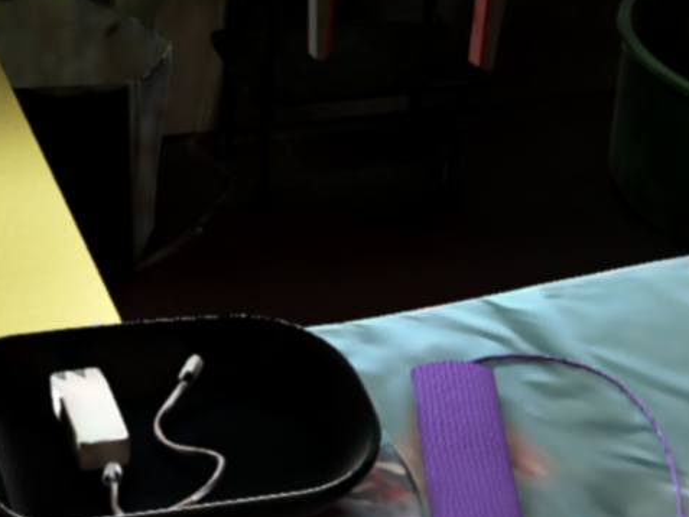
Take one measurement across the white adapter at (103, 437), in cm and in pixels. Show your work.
Physical size: about 3.6 cm
Opposite edges: (72, 451), (125, 428)
Apparent size = sqrt((125 - 72)^2 + (451 - 428)^2) = 58 px
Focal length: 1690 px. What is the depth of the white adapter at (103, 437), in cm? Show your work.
Depth = focal length * physical size / apparent size = 1690 * 3.6 / 58 = 104.9 cm
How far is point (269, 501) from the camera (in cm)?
96.8
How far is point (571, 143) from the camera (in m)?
2.188
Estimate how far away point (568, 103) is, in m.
2.272
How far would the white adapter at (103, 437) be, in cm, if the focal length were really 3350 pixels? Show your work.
Depth = focal length * physical size / apparent size = 3350 * 3.6 / 58 = 207.9 cm
